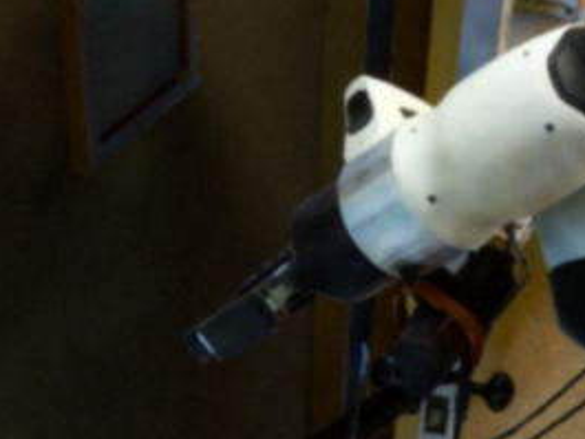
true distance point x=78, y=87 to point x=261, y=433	0.992 m.
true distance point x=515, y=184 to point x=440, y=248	0.071 m.
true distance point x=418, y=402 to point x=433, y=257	0.376 m.
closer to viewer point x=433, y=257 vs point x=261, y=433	Point x=433, y=257.
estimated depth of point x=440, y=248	0.692 m.
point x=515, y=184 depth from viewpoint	0.641 m.
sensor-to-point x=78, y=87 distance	1.204 m.
